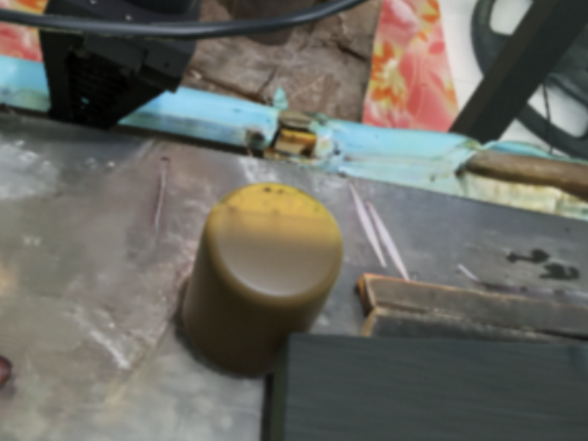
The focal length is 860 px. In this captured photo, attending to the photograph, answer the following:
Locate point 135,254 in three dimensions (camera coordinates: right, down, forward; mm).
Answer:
(-74, 16, 394)

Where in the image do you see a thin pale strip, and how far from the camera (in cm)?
(370, 238), 42.8 cm

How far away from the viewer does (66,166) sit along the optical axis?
409mm

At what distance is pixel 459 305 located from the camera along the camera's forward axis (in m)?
0.40

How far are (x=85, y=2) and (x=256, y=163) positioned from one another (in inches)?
4.73

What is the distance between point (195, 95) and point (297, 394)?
214 millimetres

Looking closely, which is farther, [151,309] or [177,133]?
[177,133]

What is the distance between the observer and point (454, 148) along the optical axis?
50.6 centimetres

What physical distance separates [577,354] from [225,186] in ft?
0.59

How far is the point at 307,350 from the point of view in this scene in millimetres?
339

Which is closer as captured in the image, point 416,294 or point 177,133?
point 416,294

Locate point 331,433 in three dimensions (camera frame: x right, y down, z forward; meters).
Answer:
(0.014, 0.081, 0.324)

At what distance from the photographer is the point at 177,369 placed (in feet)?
1.22

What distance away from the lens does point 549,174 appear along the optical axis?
517mm

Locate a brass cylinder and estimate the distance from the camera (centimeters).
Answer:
[251,248], 32.4 centimeters

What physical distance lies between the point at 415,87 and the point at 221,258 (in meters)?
1.15

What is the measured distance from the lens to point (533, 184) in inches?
20.55

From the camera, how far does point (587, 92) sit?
146.6 centimetres
